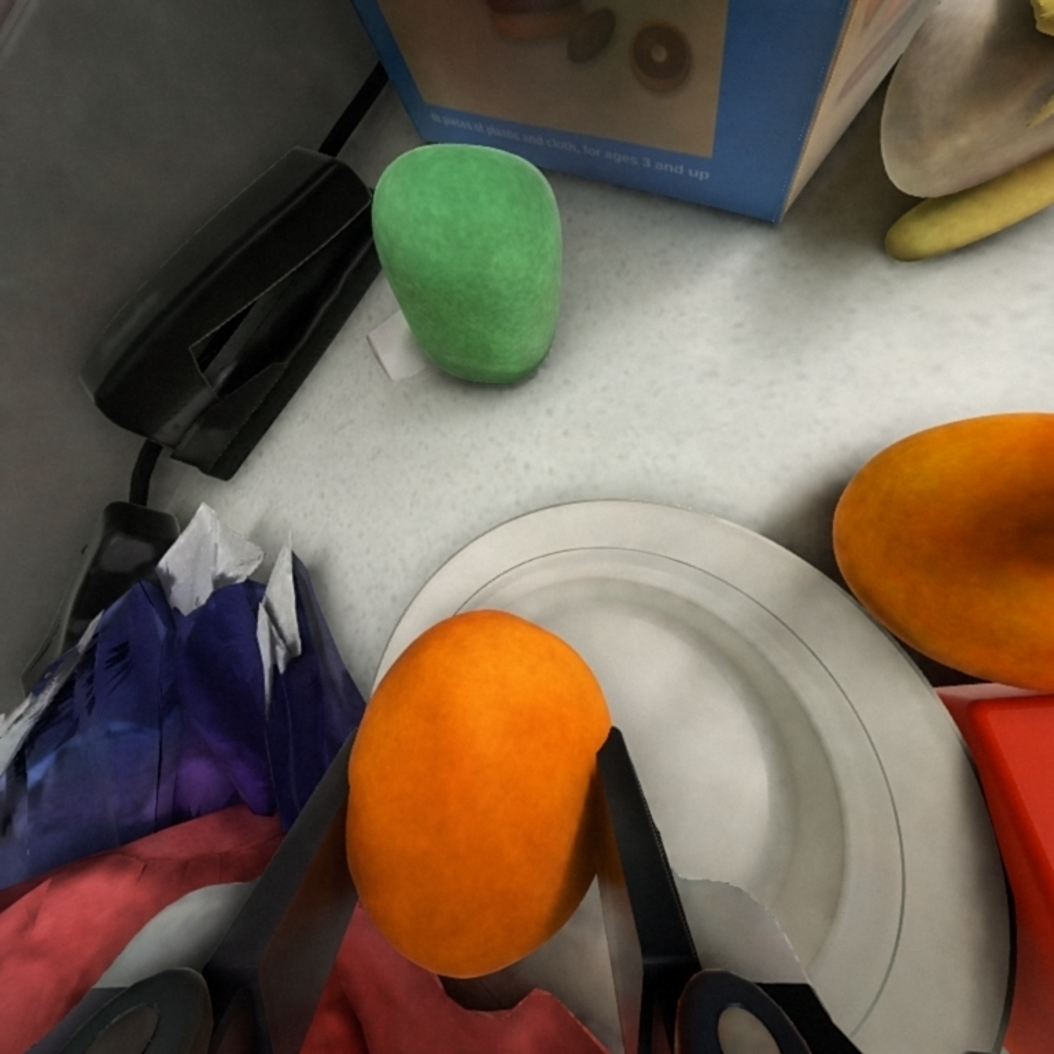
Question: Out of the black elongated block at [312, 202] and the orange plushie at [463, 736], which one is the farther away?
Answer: The black elongated block.

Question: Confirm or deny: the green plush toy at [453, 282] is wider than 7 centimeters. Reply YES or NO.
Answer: NO.

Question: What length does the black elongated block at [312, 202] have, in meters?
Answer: About 0.150 meters.

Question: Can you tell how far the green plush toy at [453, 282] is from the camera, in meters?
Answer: About 0.103 meters.

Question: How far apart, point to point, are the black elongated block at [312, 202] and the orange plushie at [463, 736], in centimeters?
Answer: About 21.3 centimeters.

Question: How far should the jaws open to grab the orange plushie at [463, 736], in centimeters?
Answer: About 4.3 centimeters.

